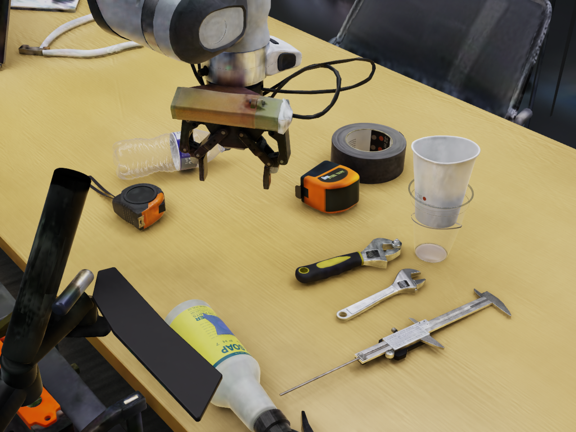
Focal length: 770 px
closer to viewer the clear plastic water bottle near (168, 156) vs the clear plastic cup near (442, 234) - the clear plastic cup
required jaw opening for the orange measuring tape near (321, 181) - 99 millimetres
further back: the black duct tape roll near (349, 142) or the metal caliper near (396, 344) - the black duct tape roll
